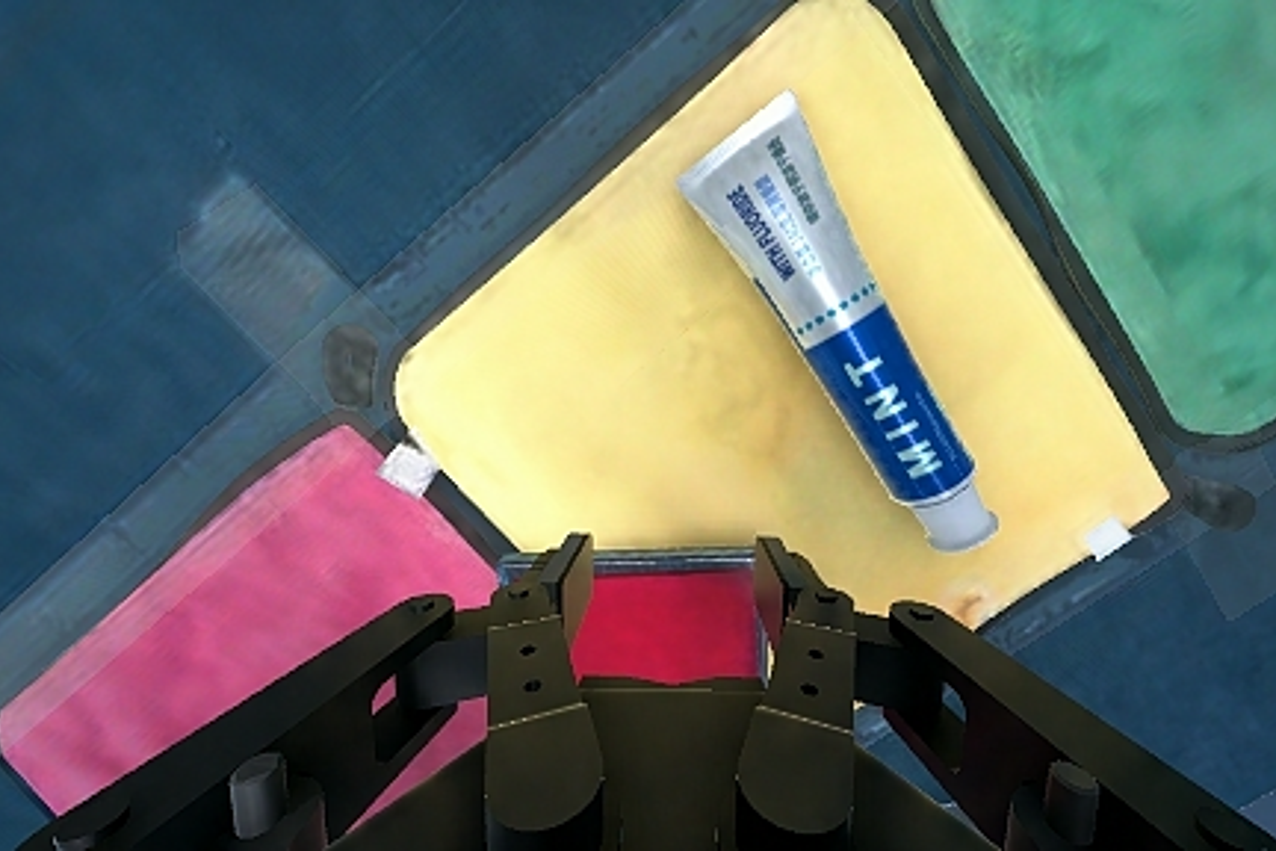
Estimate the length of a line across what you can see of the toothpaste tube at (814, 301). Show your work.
Actual size ~ 16.9 cm
Edges: (732, 134), (914, 504)
Apparent size = sqrt((914 - 732)**2 + (504 - 134)**2) = 412 px
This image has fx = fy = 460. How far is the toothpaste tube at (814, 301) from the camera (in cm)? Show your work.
Distance from the camera = focal length * actual size / apparent size = 460 * 16.9 / 412 = 18.9 cm
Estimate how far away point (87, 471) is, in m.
0.225
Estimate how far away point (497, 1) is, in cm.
19.0
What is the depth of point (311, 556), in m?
0.229
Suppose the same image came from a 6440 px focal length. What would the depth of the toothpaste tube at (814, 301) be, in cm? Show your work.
Distance from the camera = focal length * actual size / apparent size = 6440 * 16.9 / 412 = 264.2 cm
